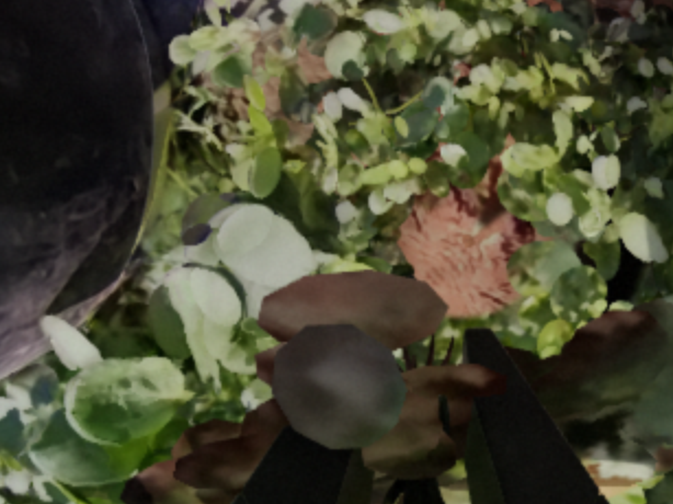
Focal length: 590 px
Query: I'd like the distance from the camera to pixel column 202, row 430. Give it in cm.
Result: Roughly 8.3 cm.
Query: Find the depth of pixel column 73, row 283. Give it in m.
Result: Roughly 0.263 m.
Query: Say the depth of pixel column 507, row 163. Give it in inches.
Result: Roughly 8.6 in.
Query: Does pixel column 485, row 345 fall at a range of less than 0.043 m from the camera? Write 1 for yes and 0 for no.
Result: 0
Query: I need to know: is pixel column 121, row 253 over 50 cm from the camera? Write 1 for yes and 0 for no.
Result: 0
